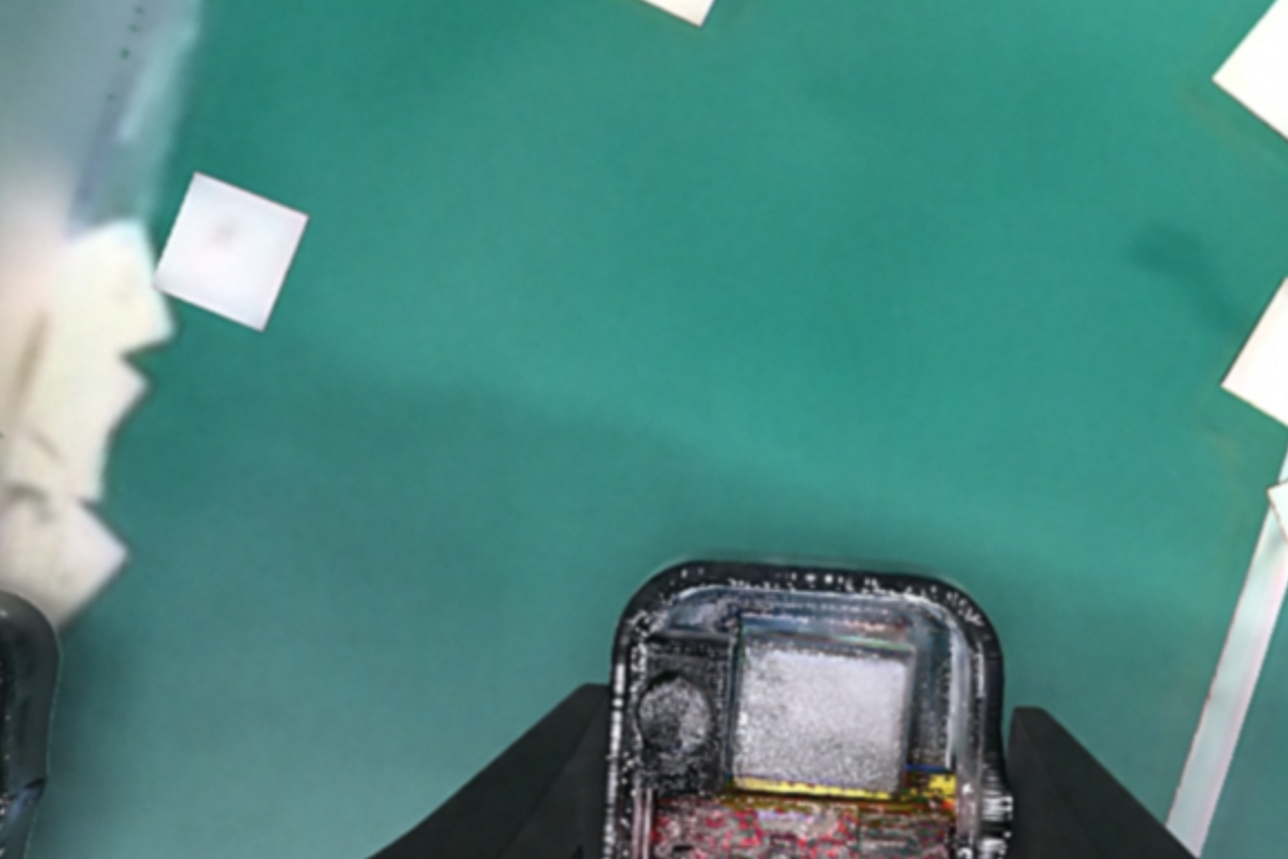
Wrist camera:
estimated depth of the white square at x=225, y=274 (metres)	0.14
